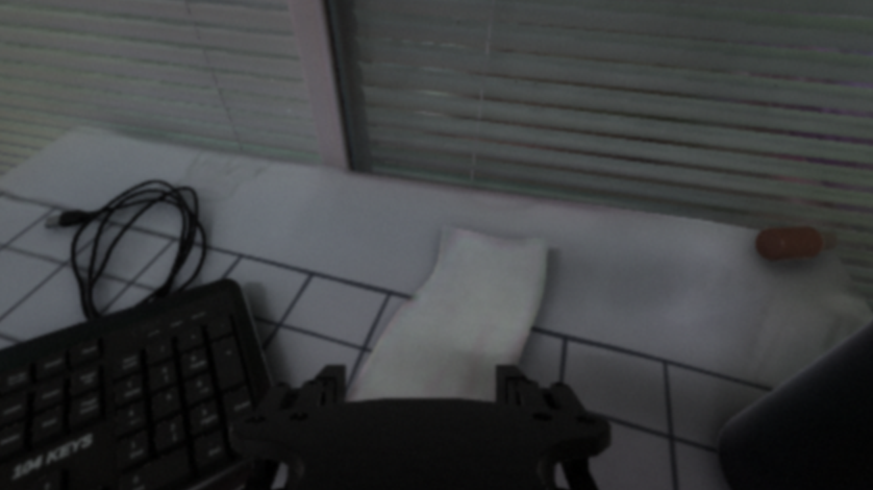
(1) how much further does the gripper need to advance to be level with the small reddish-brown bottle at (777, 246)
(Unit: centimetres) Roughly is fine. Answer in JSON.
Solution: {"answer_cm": 17}
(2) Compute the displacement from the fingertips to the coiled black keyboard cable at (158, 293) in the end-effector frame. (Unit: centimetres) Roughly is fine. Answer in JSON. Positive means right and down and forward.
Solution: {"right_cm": -20, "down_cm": -3, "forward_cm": 15}
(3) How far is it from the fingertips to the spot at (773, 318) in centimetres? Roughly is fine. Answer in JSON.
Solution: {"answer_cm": 31}
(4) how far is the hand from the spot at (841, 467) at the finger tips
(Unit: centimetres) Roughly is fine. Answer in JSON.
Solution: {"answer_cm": 18}
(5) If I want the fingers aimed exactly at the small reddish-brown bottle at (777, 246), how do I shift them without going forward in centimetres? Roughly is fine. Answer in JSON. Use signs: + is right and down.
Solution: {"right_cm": 30, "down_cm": -7}
